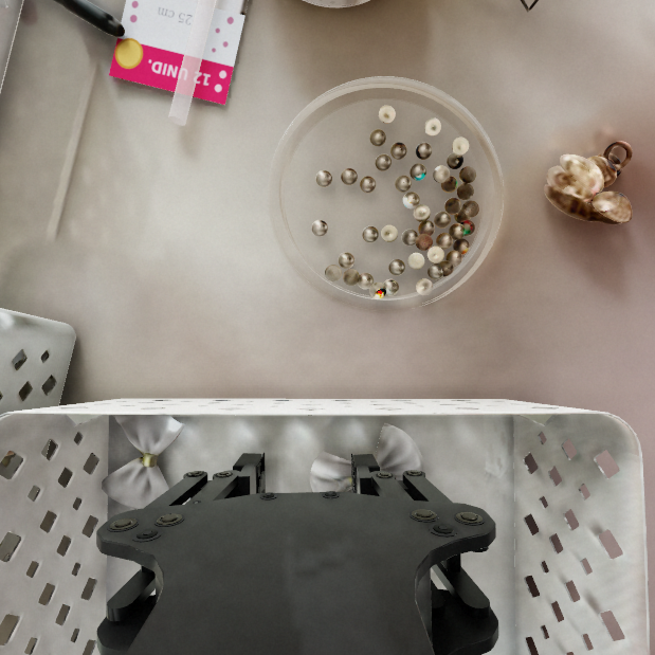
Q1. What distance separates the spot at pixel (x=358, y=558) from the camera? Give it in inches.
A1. 3.2 inches

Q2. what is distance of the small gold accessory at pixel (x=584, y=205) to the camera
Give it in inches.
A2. 6.8 inches

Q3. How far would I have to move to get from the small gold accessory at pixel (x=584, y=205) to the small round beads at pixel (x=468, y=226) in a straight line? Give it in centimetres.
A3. 4.8 centimetres

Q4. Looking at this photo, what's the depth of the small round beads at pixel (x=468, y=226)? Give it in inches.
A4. 6.9 inches

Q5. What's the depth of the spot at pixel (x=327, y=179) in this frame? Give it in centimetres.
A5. 17.5 centimetres

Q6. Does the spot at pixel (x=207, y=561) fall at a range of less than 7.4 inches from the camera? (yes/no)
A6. yes

